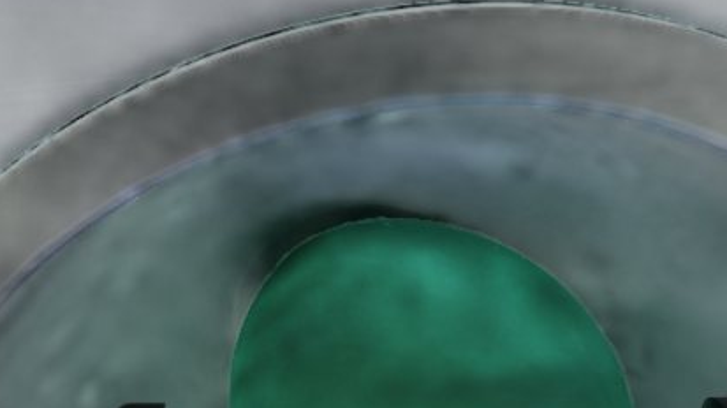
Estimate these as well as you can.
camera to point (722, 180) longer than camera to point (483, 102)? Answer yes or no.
Yes.

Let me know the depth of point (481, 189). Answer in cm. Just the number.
18.8

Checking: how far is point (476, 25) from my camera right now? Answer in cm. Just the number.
10.9

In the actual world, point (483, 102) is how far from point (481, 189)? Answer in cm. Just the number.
7.6

